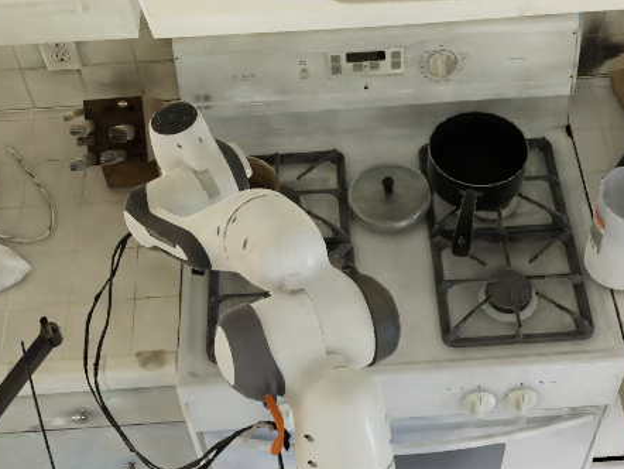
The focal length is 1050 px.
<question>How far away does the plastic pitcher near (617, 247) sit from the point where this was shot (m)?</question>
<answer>1.73</answer>
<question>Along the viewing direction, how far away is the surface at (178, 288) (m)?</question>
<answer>1.88</answer>
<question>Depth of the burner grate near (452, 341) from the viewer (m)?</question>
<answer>1.78</answer>
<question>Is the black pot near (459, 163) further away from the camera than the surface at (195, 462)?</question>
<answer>Yes.</answer>
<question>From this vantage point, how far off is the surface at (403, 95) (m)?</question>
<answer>1.96</answer>
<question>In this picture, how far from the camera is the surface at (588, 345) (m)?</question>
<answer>1.77</answer>
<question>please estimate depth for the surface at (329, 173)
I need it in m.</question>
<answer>2.06</answer>
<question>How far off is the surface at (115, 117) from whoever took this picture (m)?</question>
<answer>1.84</answer>
